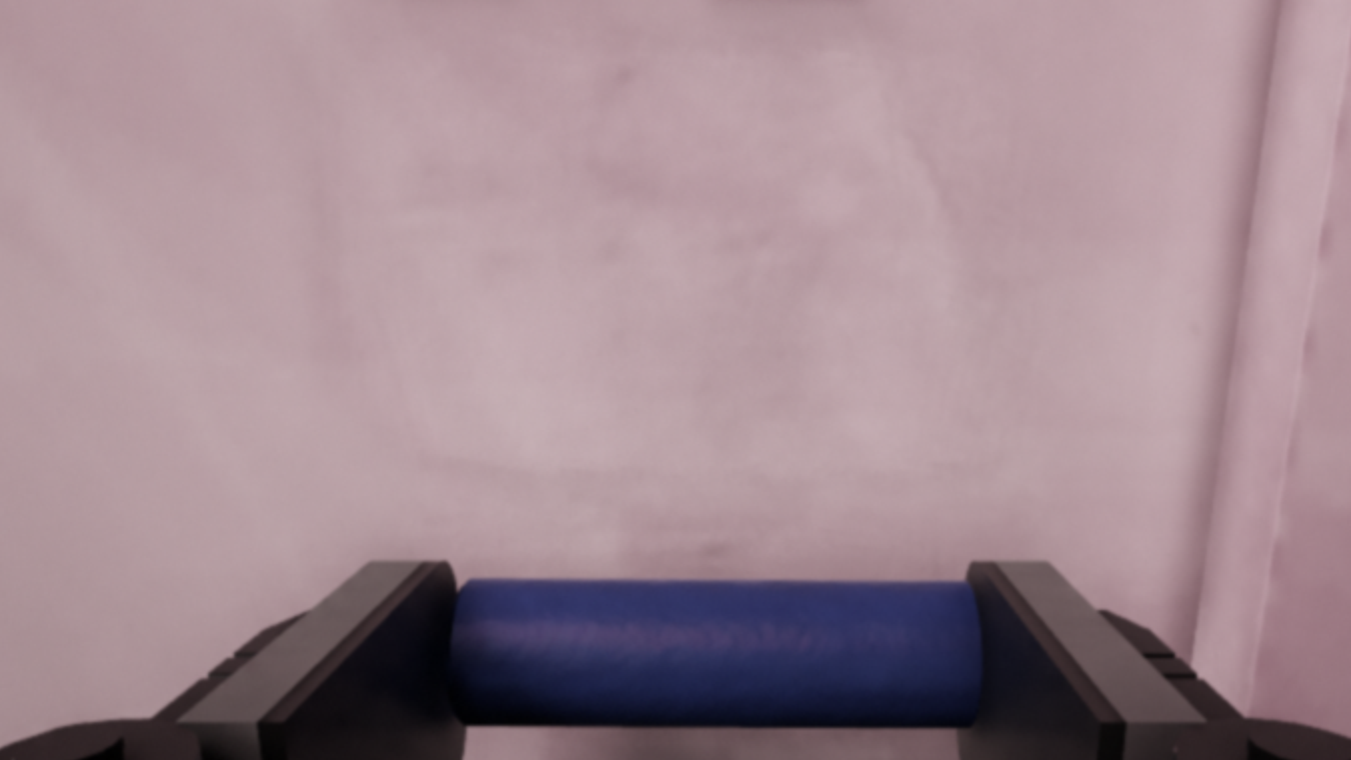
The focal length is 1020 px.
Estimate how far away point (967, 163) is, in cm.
11.4
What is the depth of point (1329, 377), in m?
0.106
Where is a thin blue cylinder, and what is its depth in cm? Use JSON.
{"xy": [497, 665], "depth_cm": 9.2}
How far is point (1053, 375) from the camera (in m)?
0.120
